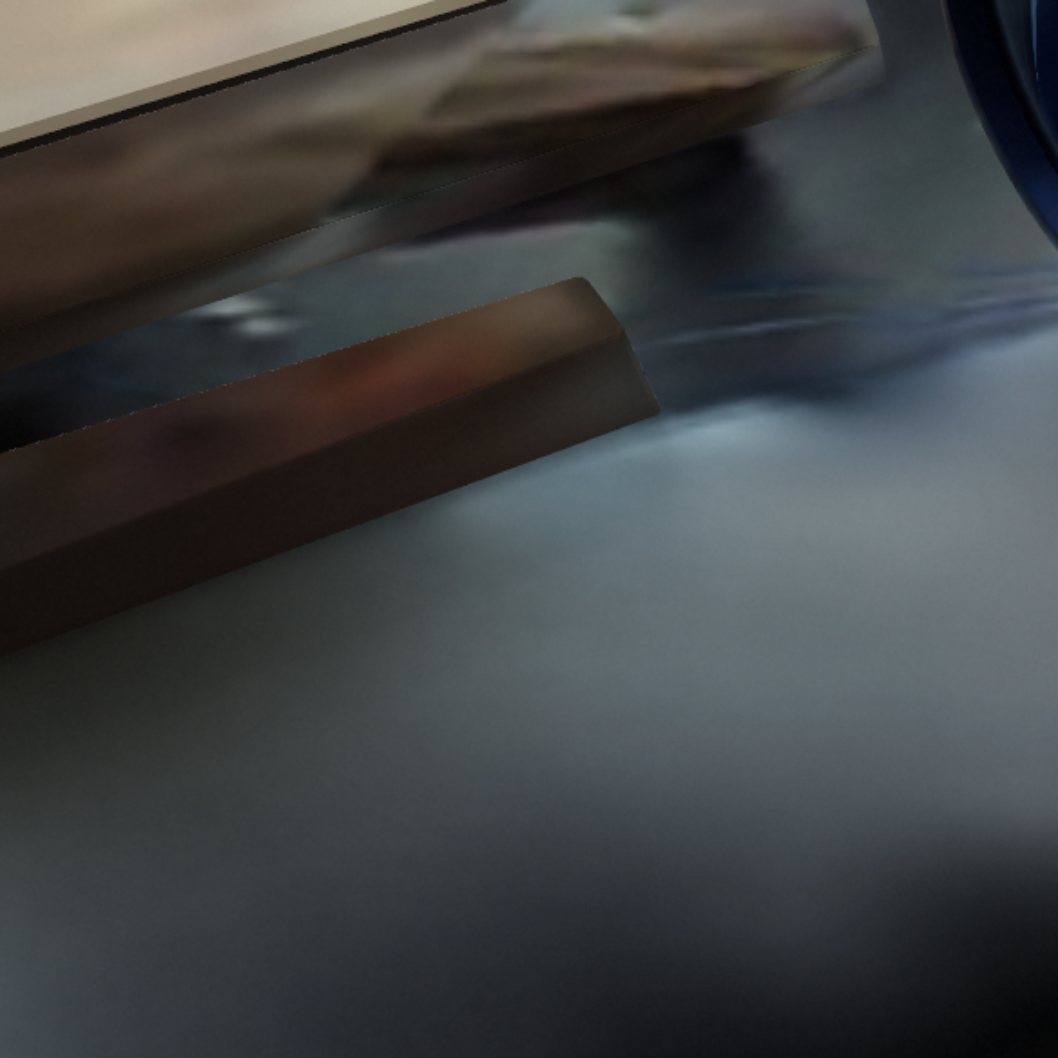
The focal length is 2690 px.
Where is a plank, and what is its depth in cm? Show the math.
Position in the image: (495, 133)
Edge pixels: (213, 92), (275, 282)
Size in pixels = √((275 − 213)² + (282 − 92)²) = 200 px
True size ≈ 10.0 cm
Distance from the camera = focal length × true size / size in pixels = 2690 × 10.0 / 200 = 134.5 cm
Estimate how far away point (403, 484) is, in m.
1.309
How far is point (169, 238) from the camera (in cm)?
134.3
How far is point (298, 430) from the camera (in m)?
1.260
